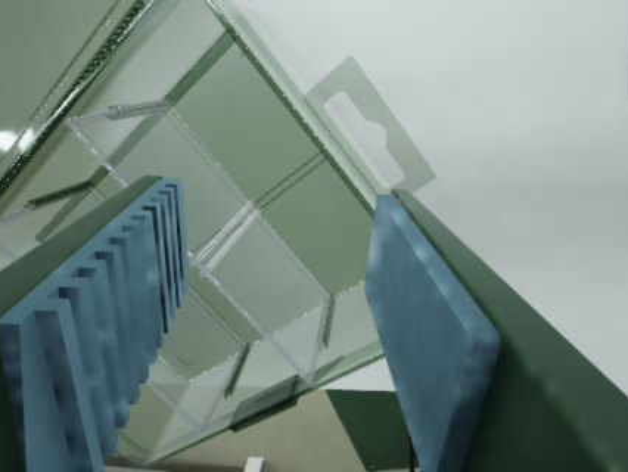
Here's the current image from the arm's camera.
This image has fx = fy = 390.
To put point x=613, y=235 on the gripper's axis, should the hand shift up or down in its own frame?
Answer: down
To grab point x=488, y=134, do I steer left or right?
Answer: right
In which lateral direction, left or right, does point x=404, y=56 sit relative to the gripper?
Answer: right
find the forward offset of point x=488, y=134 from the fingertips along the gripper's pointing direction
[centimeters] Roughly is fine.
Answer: 6 cm
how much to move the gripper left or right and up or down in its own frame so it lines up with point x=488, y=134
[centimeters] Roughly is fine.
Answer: right 7 cm / up 1 cm
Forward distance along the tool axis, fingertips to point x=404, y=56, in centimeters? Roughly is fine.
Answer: 7 cm
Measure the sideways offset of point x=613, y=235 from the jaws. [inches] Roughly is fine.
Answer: right 5 in
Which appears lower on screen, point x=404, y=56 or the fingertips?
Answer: the fingertips
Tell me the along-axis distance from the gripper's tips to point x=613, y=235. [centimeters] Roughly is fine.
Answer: 5 cm
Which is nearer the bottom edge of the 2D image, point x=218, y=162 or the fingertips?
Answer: the fingertips
